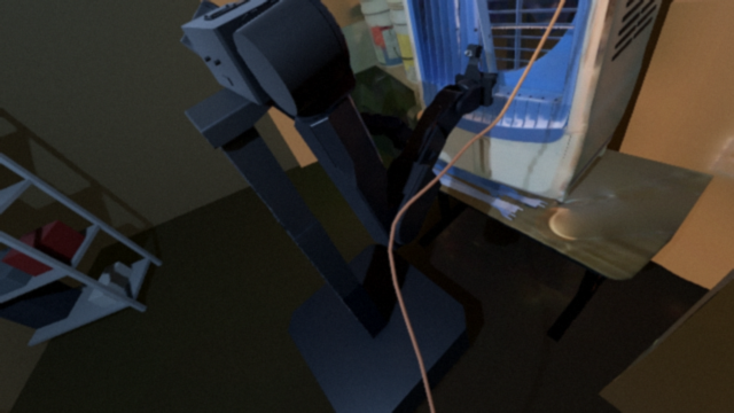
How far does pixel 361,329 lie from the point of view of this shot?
121.5 centimeters.
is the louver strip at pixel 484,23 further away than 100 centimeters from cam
nope
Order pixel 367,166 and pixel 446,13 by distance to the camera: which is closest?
It's pixel 367,166.
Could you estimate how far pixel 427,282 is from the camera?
About 126.7 centimeters.
